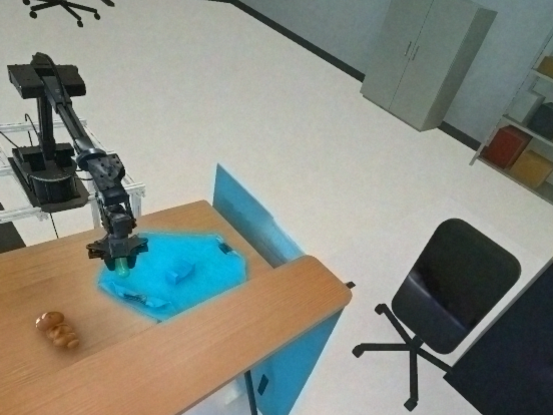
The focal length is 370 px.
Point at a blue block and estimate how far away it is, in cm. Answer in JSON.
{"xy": [183, 269], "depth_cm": 83.9}
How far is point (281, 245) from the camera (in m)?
0.993
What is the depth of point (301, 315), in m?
0.687
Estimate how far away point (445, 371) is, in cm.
169.7
